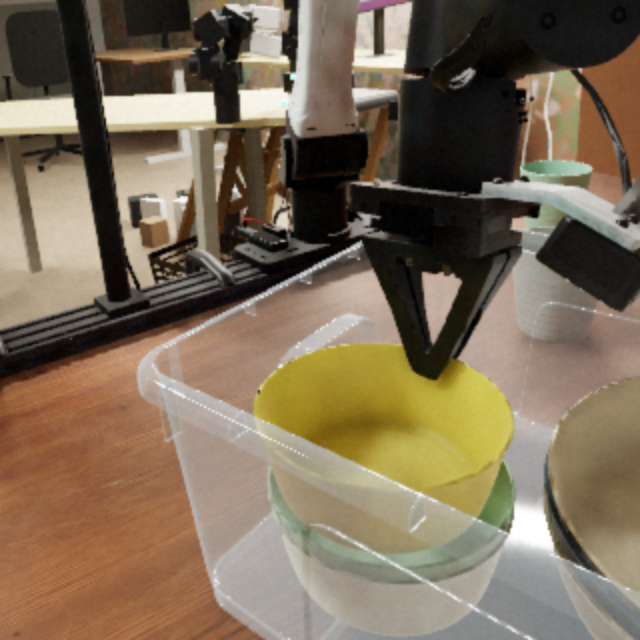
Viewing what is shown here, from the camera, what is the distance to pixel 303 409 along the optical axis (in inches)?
14.79

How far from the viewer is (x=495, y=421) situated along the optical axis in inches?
13.43

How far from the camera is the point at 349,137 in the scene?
2.209 ft

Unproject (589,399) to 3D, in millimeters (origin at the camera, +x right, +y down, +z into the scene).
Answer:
(140, 39, 384)

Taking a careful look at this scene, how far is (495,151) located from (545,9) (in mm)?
90

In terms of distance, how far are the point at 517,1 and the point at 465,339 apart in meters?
0.18

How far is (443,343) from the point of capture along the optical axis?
362mm

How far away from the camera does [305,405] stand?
377 mm

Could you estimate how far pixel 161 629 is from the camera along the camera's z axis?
355 millimetres

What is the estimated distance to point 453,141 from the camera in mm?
318

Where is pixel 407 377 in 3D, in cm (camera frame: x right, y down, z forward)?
(4.6, 2.9, 38.4)

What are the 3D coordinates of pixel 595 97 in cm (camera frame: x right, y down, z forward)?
(16.8, -13.9, 42.2)

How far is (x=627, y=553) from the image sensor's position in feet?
1.16

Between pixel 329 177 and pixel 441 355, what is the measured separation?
40.7 centimetres

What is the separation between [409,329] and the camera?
1.212 feet

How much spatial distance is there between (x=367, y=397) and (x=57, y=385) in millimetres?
301

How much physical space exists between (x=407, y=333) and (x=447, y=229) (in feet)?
0.26
